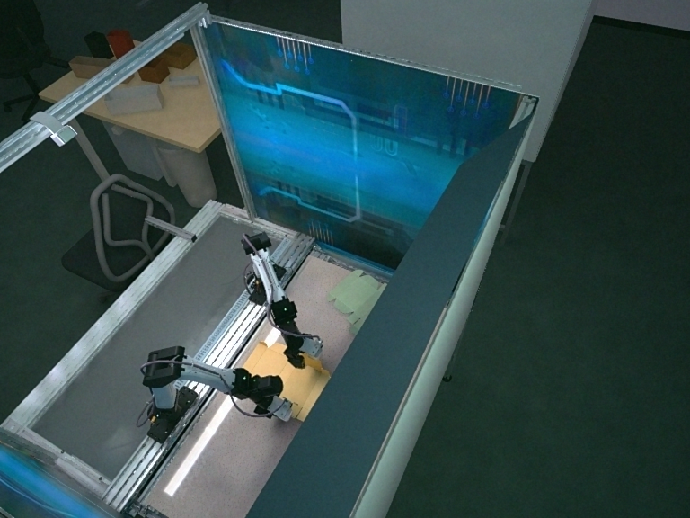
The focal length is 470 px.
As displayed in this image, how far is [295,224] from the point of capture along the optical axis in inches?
84.39

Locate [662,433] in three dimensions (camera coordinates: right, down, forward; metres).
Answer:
(1.536, 0.845, 2.285)

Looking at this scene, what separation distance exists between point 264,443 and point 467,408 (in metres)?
1.209

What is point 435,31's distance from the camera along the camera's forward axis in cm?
217.5

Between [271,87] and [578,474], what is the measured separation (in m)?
2.148

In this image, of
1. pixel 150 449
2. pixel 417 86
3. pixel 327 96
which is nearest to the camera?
pixel 417 86

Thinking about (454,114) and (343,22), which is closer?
(454,114)

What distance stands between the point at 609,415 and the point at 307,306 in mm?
1635

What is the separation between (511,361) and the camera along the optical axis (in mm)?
2549

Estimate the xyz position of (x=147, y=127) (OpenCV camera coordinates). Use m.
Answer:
(-1.118, -0.746, 2.680)

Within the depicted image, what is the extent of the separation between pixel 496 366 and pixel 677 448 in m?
0.882

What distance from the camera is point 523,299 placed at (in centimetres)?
277.6

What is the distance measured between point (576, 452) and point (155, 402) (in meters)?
1.919

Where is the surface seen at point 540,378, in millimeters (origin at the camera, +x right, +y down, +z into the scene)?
(1027, 626, 2484)

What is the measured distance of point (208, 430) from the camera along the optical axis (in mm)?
1644

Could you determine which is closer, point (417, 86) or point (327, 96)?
point (417, 86)

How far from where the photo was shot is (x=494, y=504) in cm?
213.8

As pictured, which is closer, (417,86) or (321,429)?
(321,429)

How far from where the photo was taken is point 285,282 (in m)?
2.036

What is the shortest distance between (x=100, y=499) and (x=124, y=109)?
2099 mm

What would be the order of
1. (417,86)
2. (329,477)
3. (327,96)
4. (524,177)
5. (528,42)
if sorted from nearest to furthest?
(329,477) → (417,86) → (327,96) → (528,42) → (524,177)

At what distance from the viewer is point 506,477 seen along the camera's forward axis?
7.222ft

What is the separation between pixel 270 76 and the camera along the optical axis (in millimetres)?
1552
